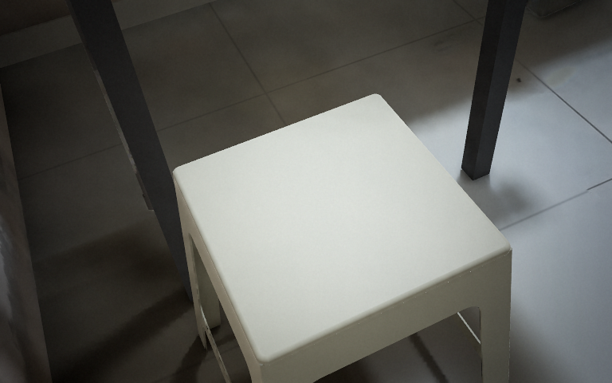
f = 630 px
### What's the camera's distance to pixel (x=259, y=142)?
30.9 inches

### What's the depth to pixel (x=175, y=225)?
39.6 inches

### Let me know the depth of pixel (x=315, y=128).
31.2 inches

